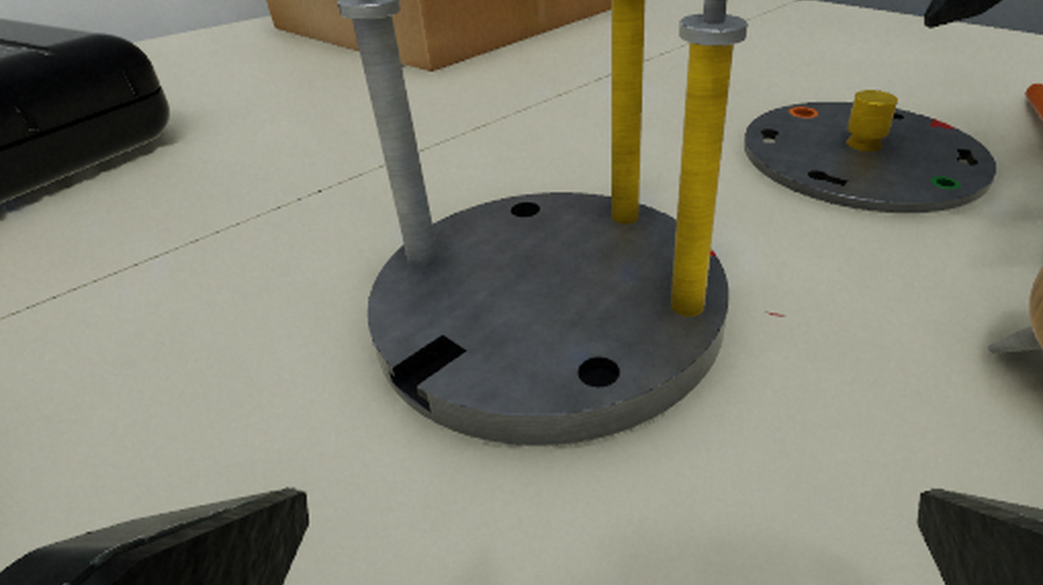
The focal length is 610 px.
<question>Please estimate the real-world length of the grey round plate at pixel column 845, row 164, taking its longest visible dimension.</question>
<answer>about 13.5 centimeters</answer>
